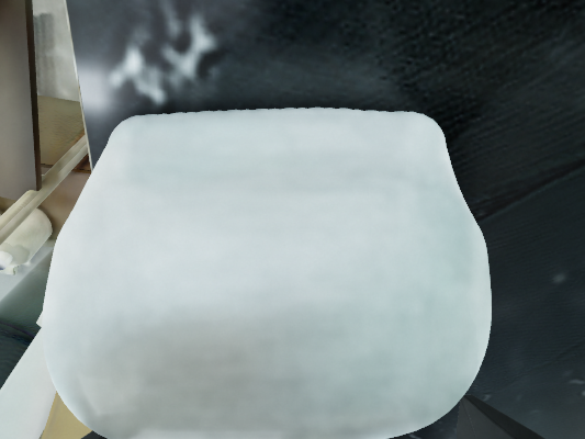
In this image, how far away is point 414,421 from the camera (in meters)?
0.061

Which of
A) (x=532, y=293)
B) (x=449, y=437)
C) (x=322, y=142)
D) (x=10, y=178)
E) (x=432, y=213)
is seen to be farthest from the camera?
(x=10, y=178)

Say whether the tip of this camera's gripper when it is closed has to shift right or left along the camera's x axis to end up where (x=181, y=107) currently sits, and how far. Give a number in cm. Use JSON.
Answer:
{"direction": "left", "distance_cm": 3.1}

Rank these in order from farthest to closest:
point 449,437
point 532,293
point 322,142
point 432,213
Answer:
point 449,437, point 532,293, point 322,142, point 432,213

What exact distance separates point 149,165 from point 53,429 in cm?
63.6

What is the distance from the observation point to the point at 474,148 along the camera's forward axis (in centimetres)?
11.5

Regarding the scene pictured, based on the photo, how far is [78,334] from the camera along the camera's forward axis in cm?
5.7

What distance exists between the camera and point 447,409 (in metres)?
0.065

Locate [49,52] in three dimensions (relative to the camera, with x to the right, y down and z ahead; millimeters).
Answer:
(-562, -389, 928)

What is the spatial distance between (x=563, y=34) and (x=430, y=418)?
0.320 ft

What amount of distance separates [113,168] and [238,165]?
2.7 centimetres

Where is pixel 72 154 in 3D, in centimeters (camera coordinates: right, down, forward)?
(-40.8, -12.2, 74.2)

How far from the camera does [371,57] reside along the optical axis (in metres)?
0.101

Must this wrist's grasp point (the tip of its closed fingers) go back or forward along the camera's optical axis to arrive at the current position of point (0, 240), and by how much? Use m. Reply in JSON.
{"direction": "forward", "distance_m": 0.452}

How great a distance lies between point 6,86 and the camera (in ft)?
1.781

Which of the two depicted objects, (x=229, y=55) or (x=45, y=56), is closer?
(x=229, y=55)

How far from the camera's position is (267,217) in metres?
0.062

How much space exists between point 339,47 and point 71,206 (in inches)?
32.48

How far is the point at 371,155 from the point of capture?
8.4 cm

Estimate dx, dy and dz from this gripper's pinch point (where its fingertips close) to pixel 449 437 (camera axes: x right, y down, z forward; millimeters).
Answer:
(88, 67, 112)

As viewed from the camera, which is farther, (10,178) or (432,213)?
(10,178)

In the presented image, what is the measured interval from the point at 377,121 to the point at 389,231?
0.049 meters

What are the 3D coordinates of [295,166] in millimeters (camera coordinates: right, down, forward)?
(1, -11, 78)

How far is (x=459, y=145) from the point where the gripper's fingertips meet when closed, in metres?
0.092

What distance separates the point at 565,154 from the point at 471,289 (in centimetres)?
8.3

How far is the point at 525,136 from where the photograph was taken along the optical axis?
11.3 centimetres
